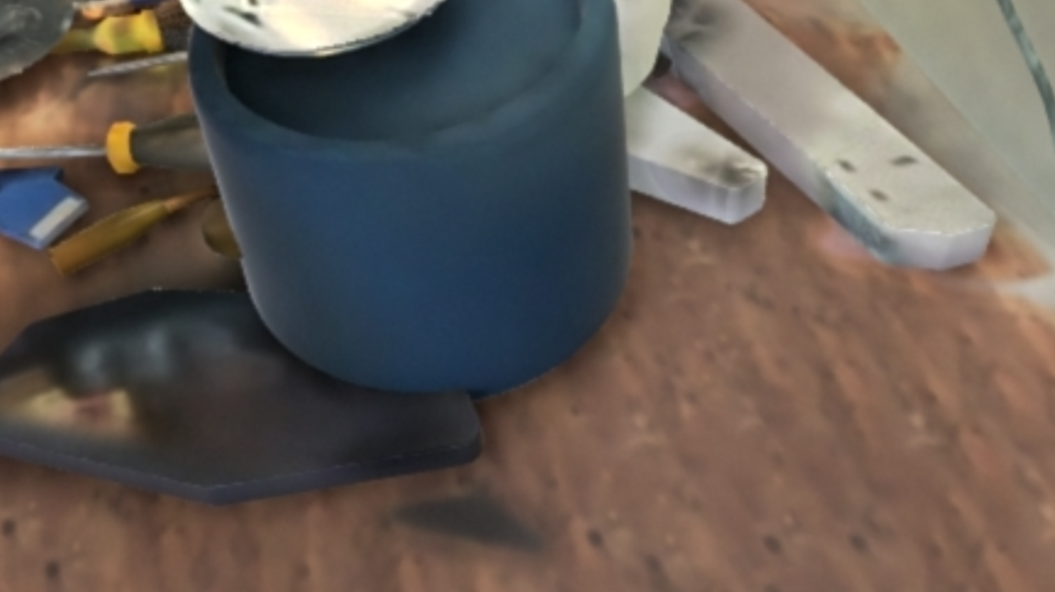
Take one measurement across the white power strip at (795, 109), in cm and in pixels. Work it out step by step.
Real size: about 5.1 cm
Opposite edges: (759, 150), (829, 73)
Size in the image = sqrt((829 - 759)^2 + (150 - 73)^2) = 104 px
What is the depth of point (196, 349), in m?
0.525
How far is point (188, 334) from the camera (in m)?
0.531
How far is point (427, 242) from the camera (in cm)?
43.6
